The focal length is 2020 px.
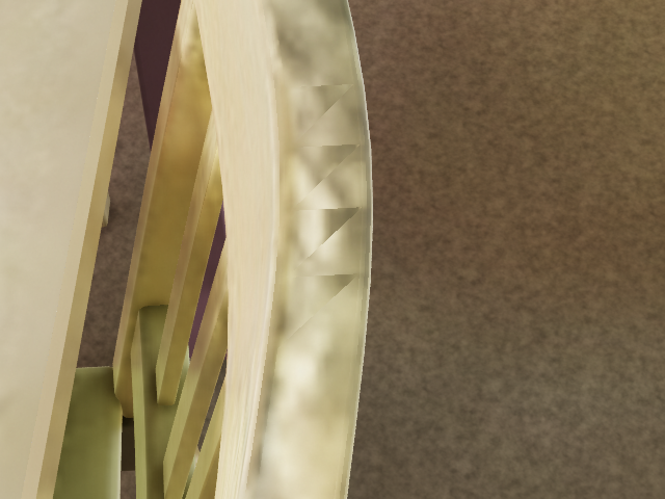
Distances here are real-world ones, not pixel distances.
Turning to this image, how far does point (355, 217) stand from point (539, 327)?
3.461ft

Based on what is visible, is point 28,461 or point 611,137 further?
point 611,137

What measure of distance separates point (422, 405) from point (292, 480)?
3.482 feet

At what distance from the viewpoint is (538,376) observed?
1.742 meters

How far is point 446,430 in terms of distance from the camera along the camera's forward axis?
1713mm

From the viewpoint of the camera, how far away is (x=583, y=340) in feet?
5.786

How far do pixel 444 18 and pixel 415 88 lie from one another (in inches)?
3.84

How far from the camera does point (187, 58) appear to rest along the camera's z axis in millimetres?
970

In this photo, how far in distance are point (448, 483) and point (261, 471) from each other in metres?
1.021

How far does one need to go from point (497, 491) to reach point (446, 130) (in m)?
0.394

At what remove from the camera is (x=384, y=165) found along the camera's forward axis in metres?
1.889

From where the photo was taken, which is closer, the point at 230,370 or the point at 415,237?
the point at 230,370

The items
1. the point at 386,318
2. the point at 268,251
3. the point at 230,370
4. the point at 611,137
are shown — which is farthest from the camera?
the point at 611,137

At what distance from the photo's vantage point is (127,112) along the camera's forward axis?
1.939 metres

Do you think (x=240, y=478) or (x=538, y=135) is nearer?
(x=240, y=478)

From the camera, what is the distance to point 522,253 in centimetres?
182.3

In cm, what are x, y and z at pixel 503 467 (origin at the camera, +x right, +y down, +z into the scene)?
(14.3, 18.2, 168.9)

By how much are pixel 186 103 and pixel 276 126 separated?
23.7 centimetres

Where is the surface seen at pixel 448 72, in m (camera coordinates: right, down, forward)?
(0.112, -0.172, 1.957)

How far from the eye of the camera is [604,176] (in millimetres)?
1873

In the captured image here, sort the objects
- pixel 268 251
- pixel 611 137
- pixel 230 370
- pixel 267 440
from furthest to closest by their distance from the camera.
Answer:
pixel 611 137, pixel 230 370, pixel 268 251, pixel 267 440

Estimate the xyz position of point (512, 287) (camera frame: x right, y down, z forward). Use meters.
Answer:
(0.161, 0.034, 1.800)

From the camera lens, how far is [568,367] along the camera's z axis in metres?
1.747
